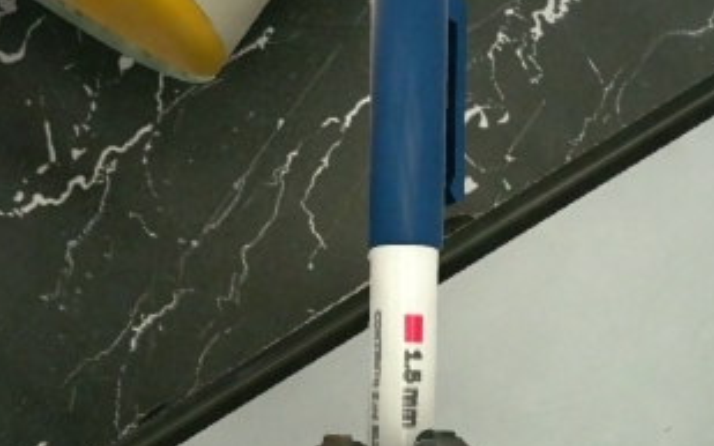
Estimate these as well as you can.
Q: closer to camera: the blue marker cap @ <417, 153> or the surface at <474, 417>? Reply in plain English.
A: The blue marker cap @ <417, 153>.
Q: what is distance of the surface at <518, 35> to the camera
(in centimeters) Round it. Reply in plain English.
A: It's about 41 cm away.
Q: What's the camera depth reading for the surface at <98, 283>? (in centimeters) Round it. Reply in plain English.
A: I'd estimate 41 cm.
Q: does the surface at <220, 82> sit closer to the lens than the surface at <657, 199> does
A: No
